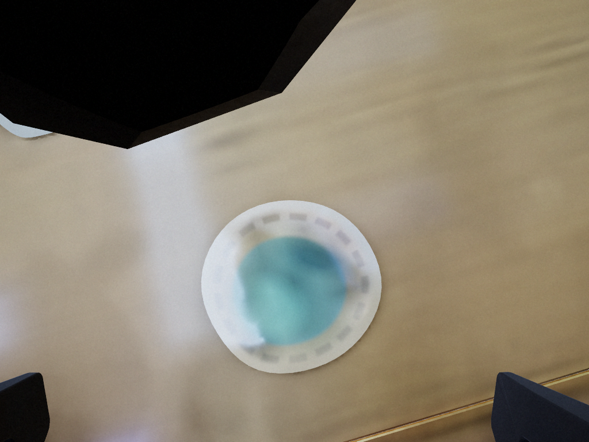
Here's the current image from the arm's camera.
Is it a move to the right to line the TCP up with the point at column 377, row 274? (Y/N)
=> Y
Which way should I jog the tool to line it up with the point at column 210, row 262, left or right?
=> left
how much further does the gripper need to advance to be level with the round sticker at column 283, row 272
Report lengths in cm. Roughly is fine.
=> around 8 cm
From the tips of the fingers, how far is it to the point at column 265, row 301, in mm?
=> around 78 mm
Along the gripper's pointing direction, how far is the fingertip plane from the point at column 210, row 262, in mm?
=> around 83 mm
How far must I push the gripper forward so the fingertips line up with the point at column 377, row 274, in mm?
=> around 80 mm
